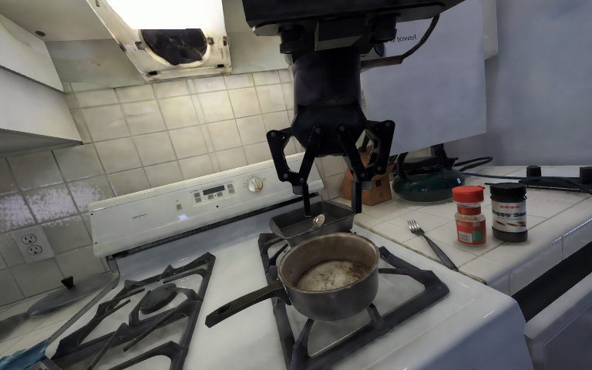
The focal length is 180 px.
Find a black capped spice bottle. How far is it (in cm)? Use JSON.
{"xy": [508, 227], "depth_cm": 33.7}
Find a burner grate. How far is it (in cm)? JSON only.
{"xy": [178, 351], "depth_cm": 27.6}
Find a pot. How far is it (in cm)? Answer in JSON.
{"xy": [334, 268], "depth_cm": 34.6}
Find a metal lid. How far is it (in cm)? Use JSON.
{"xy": [46, 305], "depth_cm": 48.1}
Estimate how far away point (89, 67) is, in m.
0.585
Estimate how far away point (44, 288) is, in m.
0.601
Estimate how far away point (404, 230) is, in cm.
46.8
